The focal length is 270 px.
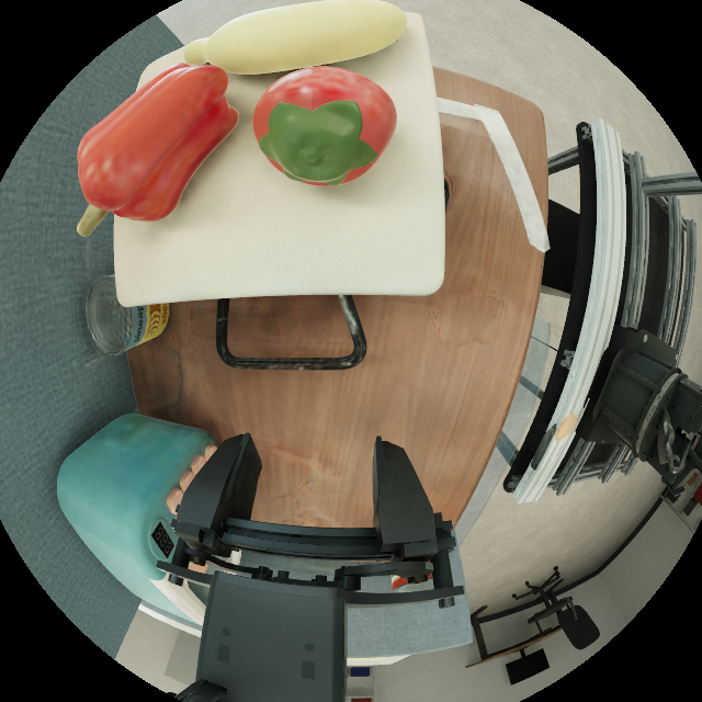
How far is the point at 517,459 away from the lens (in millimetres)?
291

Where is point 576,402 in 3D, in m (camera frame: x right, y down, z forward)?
(0.248, 0.056, 0.218)

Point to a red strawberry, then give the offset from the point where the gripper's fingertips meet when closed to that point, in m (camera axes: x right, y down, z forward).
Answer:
(315, 135), offset (0.007, -0.094, -0.059)

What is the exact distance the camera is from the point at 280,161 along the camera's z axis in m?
0.061

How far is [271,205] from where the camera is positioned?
0.277ft

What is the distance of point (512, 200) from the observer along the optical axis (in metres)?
0.168

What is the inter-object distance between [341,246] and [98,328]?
0.213m

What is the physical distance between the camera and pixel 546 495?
1.167m

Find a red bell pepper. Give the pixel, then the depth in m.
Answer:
(142, 176), 0.052 m

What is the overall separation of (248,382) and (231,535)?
16.0 cm

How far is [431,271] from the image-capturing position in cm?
9.1

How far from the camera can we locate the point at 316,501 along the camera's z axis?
0.259 m

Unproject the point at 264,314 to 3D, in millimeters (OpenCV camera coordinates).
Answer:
(-67, -28, 199)

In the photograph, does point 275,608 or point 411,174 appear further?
point 411,174

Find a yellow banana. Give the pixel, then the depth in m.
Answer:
(256, 61), 0.050 m

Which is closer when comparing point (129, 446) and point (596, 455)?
point (129, 446)

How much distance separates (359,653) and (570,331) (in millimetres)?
500

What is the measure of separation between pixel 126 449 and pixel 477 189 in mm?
350

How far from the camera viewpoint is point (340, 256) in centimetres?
9.0

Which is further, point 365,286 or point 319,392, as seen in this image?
point 319,392
